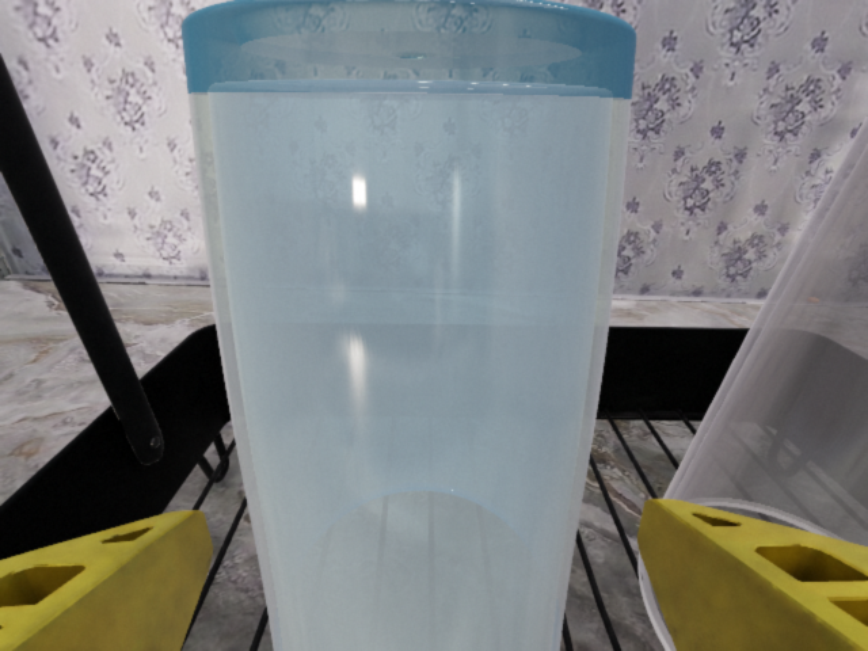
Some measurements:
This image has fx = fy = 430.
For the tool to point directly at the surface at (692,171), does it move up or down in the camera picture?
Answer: up
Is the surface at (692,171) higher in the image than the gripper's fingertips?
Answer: Yes
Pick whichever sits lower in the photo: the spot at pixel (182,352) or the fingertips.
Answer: The fingertips
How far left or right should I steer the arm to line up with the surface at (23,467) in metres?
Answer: 0.197 to the left
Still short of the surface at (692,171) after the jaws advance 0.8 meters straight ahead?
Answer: No
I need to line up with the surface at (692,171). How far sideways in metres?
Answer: 0.241 to the right
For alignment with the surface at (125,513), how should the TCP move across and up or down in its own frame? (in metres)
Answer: 0.098 to the left / 0.035 down
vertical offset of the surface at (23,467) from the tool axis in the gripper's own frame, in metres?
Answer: 0.067 down
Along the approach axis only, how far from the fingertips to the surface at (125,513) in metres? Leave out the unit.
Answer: 0.041
